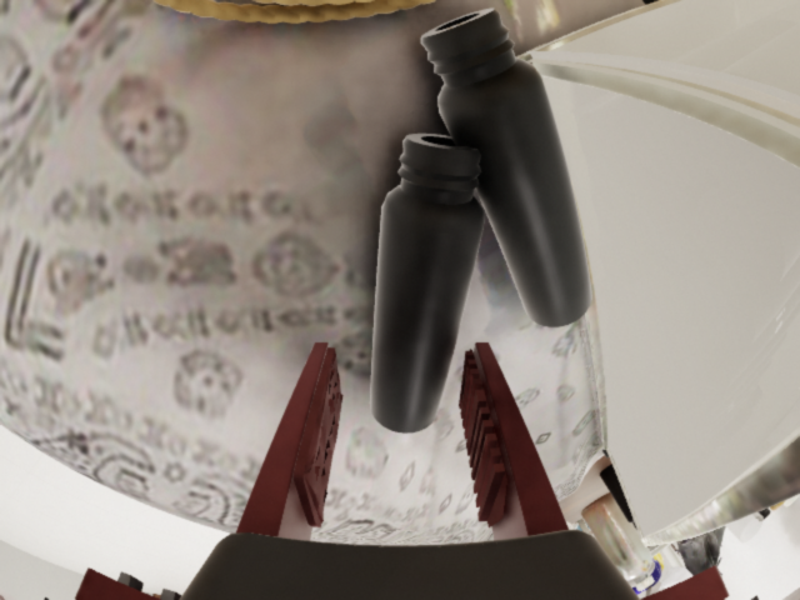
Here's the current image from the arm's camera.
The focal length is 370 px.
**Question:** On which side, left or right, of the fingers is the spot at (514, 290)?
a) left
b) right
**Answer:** b)

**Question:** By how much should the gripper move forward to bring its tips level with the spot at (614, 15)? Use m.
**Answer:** 0.016 meters

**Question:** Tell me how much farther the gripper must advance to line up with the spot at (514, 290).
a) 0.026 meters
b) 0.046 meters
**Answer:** a)

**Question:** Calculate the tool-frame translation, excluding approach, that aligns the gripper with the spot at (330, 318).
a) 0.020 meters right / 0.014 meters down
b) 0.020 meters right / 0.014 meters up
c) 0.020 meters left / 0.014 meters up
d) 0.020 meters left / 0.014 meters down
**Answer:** c)

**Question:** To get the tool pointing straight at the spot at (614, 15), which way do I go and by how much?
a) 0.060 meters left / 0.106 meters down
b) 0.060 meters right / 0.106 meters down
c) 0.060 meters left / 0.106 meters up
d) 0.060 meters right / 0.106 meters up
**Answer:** d)

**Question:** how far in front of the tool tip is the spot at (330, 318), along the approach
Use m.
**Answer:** 0.009 meters

